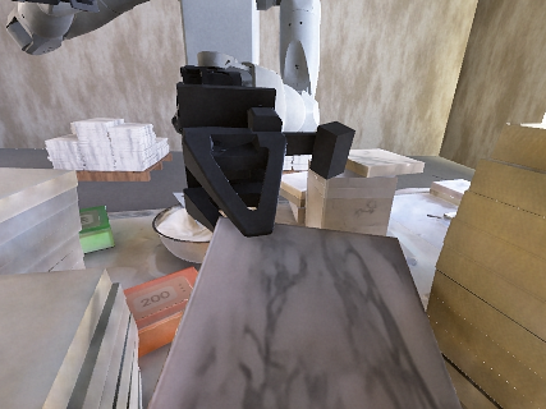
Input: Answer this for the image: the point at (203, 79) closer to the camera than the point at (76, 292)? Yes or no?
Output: no
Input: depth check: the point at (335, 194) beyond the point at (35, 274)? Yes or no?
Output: yes
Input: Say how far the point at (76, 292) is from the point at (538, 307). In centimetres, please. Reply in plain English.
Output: My estimate is 21.1 cm.
